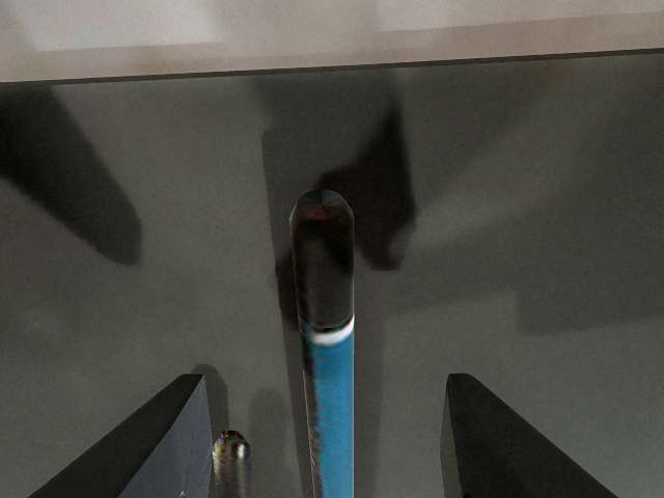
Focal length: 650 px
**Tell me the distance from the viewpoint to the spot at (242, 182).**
The depth is 7.8 cm.

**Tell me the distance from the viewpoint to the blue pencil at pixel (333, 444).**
The depth is 10.4 cm.

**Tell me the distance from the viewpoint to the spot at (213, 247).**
The depth is 8.6 cm.

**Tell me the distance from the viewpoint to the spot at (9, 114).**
The depth is 7.2 cm.

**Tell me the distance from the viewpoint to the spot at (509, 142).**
The depth is 7.4 cm.

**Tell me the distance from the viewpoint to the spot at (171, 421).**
The depth is 6.7 cm.

